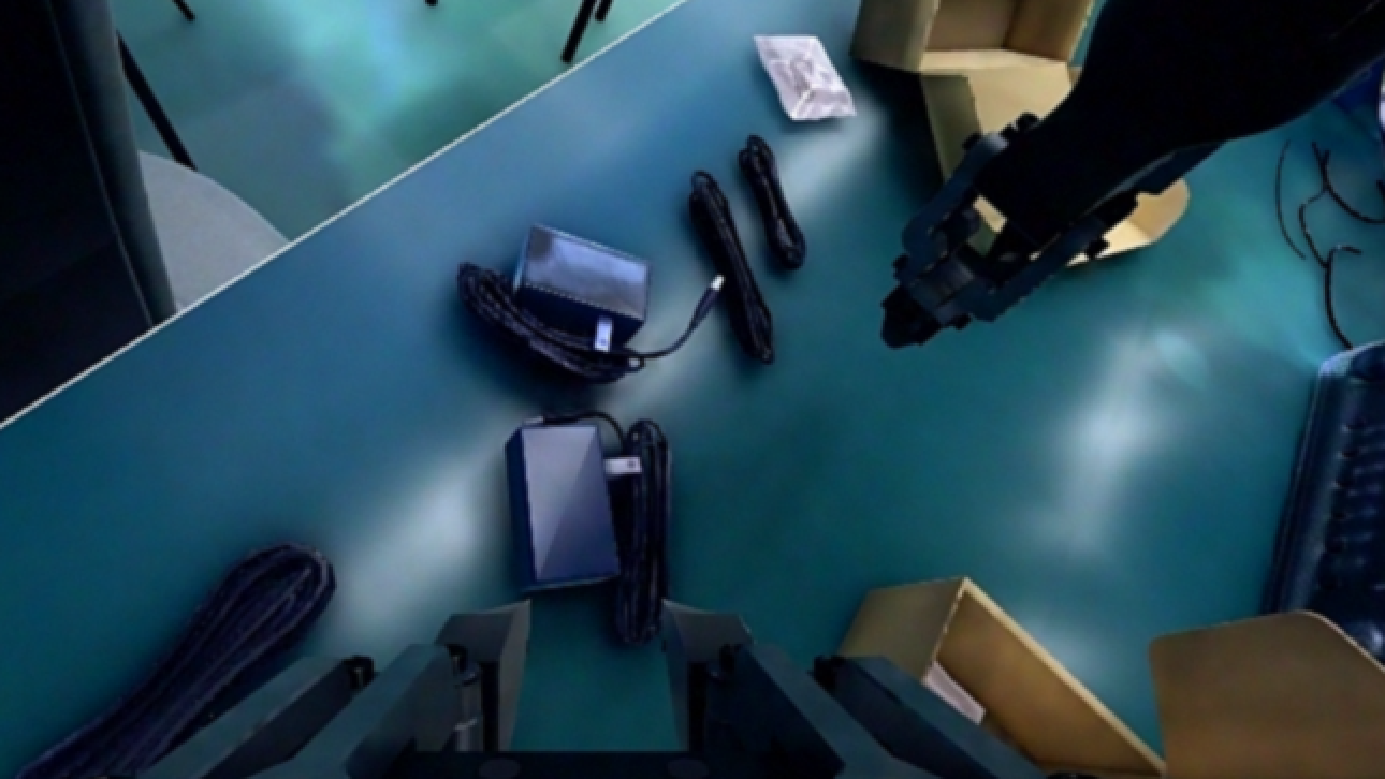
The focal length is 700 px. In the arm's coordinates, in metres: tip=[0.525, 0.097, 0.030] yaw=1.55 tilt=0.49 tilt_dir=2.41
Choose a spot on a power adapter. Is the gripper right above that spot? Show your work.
Power adapter: at (570, 456)
Spot straight below the gripper: (502, 629)
Error right in the image ≈ 0.017 m
Error up in the image ≈ 0.058 m
Image right, in the arm's axes = (cos(yaw), sin(yaw)) = (cos(1.55), sin(1.55)) = (0.021, 1.000)
Image up, in the arm's axes = (-sin(yaw), cos(yaw)) = (-1.000, 0.021)
Move = error right * image right + error up * image up = 0.017 * (0.021, 1.000) + 0.058 * (-1.000, 0.021) = (-0.058, 0.018) m
Target = tip + move = (0.525, 0.097) + (-0.058, 0.018) = (0.467, 0.115) m
Length of the move = sqrt((-0.058)^2 + 0.018^2) = 0.061 m
Lined up (within 0.02 m)? 0.061 >= 0.02, so no
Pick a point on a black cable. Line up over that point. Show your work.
Black cable: at (778, 245)
Spot straight below the gripper: (502, 629)
Error right in the image ≈ 0.136 m
Error up in the image ≈ 0.189 m
Image right, in the arm's axes = (cos(yaw), sin(yaw)) = (cos(1.55), sin(1.55)) = (0.021, 1.000)
Image up, in the arm's axes = (-sin(yaw), cos(yaw)) = (-1.000, 0.021)
Move = error right * image right + error up * image up = 0.136 * (0.021, 1.000) + 0.189 * (-1.000, 0.021) = (-0.186, 0.140) m
Target = tip + move = (0.525, 0.097) + (-0.186, 0.140) = (0.339, 0.237) m
Length of the move = sqrt((-0.186)^2 + 0.140^2) = 0.233 m
Lined up already (within 0.02 m)? 0.233 >= 0.02, so no
